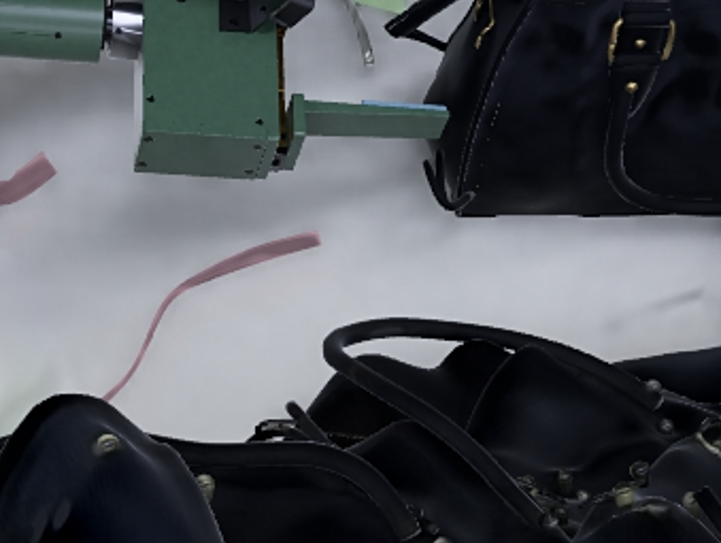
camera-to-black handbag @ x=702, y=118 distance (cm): 110.9
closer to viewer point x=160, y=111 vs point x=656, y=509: point x=656, y=509
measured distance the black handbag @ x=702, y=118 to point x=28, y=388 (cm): 39.9
